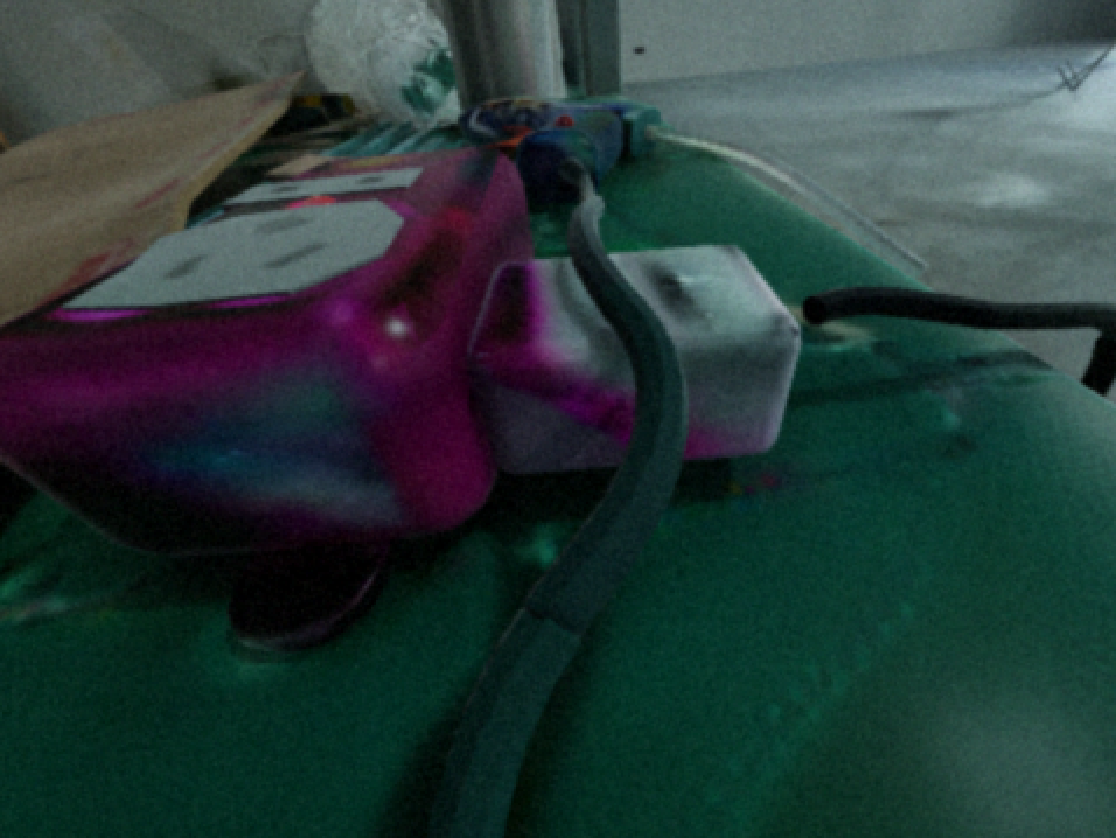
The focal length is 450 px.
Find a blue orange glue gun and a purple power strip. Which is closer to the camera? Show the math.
Blue orange glue gun: pixel (563, 155), depth ≈ 17.8 cm
Purple power strip: pixel (222, 423), depth ≈ 4.7 cm
Comparison: 4.7 < 17.8
Closer to the camera: purple power strip
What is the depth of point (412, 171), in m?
0.094
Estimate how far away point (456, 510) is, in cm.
6.2
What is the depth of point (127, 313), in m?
0.049
